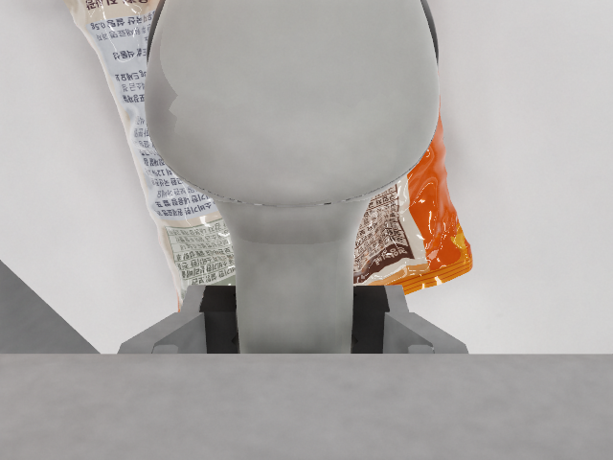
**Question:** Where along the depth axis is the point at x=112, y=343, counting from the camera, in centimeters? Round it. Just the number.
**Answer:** 42

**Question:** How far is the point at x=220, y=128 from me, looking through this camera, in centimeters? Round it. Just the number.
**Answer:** 14

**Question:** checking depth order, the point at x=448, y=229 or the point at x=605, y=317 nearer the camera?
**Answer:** point at x=448, y=229

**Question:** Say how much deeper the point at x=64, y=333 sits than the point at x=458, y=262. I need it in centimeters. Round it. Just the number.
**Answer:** 97

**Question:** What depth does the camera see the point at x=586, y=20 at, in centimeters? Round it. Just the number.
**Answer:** 34

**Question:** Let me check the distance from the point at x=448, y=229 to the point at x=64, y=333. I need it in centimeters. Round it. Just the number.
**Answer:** 111

